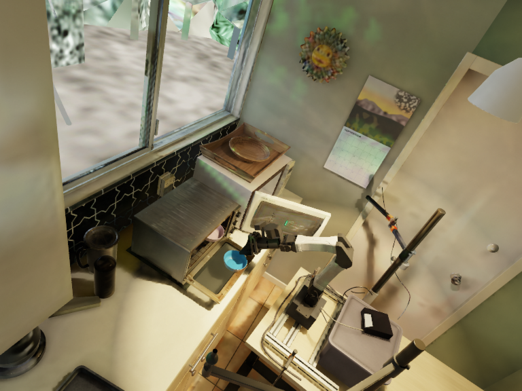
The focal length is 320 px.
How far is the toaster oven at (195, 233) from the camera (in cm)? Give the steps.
Real size ≈ 47.6 cm
Opposite edges: (166, 277), (222, 194)
Apparent size = √((222 - 166)² + (277 - 194)²) = 100 px
Distance from the camera = focal length · real size / apparent size = 320 · 47.6 / 100 = 152.3 cm
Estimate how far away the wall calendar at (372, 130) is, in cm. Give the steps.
Real size ≈ 59.8 cm
Opposite edges: (347, 179), (395, 87)
Apparent size = √((395 - 347)² + (179 - 87)²) = 104 px
Distance from the camera = focal length · real size / apparent size = 320 · 59.8 / 104 = 184.0 cm
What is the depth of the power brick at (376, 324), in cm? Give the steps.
Real size ≈ 12.6 cm
Opposite edges: (373, 335), (380, 311)
Apparent size = √((380 - 373)² + (335 - 311)²) = 25 px
Distance from the camera = focal length · real size / apparent size = 320 · 12.6 / 25 = 161.3 cm
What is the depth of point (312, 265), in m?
2.518
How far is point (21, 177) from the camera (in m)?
0.513
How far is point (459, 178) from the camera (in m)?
1.779
